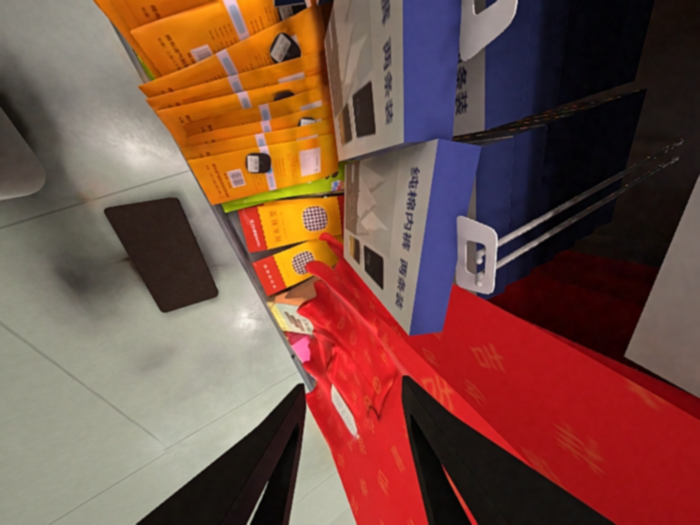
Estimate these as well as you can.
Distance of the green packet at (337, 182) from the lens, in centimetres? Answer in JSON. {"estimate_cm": 57.1}
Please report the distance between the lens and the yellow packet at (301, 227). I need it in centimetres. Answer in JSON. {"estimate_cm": 58.0}
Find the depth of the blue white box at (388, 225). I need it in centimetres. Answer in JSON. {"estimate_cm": 19.0}
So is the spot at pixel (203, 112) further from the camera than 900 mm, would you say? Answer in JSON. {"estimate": false}
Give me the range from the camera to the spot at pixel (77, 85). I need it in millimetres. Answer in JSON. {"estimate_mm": 464}
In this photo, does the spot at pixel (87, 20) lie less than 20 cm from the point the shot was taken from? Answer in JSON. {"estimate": false}
